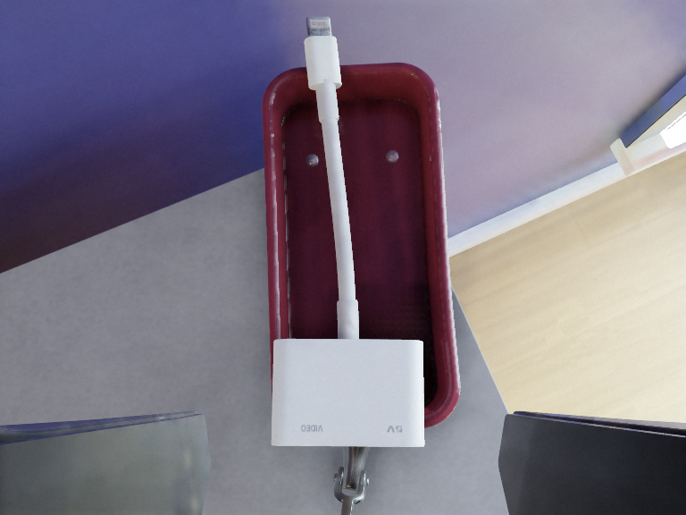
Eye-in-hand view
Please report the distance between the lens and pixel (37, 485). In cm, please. Looks like 5.9 cm.
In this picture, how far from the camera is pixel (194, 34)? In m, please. The camera is 0.240 m from pixel (194, 34).
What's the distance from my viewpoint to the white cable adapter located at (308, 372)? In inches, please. That's 7.4 in.
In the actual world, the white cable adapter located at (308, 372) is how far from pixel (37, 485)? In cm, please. Roughly 12.9 cm in a straight line.
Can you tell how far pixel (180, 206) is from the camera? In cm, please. Pixel (180, 206) sits about 24.8 cm away.
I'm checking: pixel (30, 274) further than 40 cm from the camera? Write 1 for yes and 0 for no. 0
